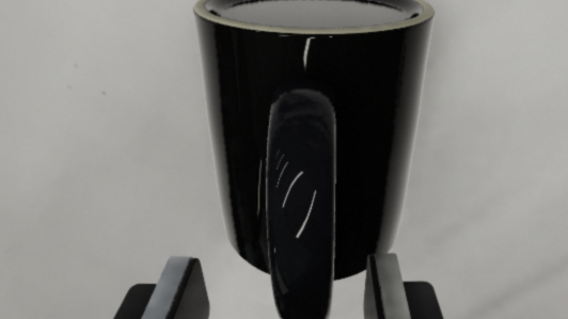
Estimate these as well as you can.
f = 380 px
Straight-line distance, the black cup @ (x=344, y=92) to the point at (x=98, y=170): 19.3 cm.
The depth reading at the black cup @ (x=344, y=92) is 10.5 cm.
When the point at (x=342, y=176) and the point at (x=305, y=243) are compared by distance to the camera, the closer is the point at (x=305, y=243).
